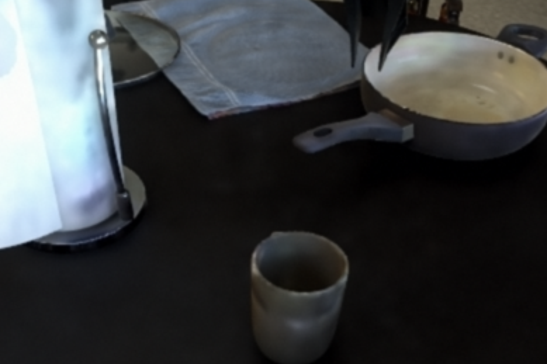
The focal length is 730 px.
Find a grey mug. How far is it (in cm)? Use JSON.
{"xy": [295, 309], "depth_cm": 63.5}
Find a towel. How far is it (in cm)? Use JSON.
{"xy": [288, 44], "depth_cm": 120.3}
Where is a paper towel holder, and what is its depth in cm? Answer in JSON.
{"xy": [135, 211], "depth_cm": 84.8}
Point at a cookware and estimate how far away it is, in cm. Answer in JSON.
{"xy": [490, 115], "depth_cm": 106.0}
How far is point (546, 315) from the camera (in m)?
0.767
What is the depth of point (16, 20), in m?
0.659
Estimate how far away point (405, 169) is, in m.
0.959
